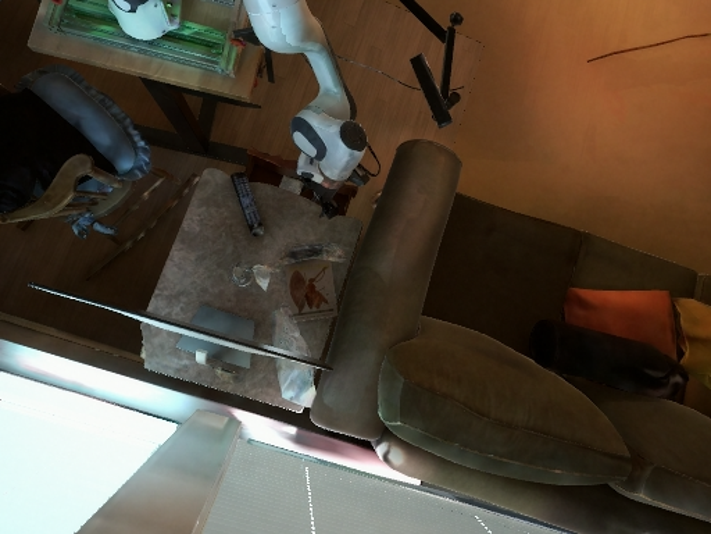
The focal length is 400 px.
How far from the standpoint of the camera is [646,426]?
1164 millimetres

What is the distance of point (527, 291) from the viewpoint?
1489 millimetres

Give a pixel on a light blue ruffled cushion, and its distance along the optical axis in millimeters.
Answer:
(100, 130), 1335 millimeters

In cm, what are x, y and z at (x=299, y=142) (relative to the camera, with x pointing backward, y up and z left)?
(-91.8, 28.7, 13.0)

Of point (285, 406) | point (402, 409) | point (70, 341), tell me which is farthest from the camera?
point (70, 341)

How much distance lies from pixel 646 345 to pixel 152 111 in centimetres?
220.4

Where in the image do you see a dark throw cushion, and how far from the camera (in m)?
(617, 356), 1.277 m

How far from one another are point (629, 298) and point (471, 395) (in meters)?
0.895

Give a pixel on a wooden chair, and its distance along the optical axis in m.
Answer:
[81, 167], 1.106 m

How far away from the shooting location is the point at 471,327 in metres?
1.443

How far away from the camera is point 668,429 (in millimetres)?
1155

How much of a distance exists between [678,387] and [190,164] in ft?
6.863

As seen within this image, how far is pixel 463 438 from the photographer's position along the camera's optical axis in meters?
1.004

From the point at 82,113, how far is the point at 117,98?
57.4 cm

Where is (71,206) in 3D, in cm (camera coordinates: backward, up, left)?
(-124.7, 18.9, 89.0)

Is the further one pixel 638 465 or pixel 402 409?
pixel 638 465

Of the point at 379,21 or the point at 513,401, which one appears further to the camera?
the point at 379,21

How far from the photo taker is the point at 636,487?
106.3 centimetres

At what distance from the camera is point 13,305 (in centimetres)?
164.5

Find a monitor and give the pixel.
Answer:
(206, 338)

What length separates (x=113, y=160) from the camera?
1.333m

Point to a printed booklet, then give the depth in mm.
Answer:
[302, 284], 1284 mm
